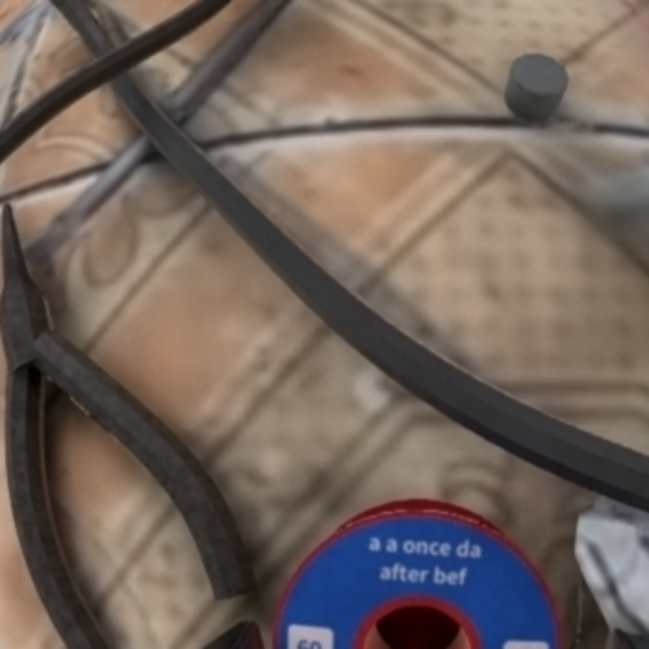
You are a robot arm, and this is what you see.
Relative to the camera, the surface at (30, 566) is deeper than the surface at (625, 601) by 0.038 metres.
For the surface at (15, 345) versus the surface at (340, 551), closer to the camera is the surface at (340, 551).
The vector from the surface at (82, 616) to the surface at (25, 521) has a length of 0.026 metres.
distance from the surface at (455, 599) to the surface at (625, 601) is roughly 0.030 metres
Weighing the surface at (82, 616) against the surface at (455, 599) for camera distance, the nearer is the surface at (455, 599).
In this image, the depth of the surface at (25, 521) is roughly 0.114 metres.
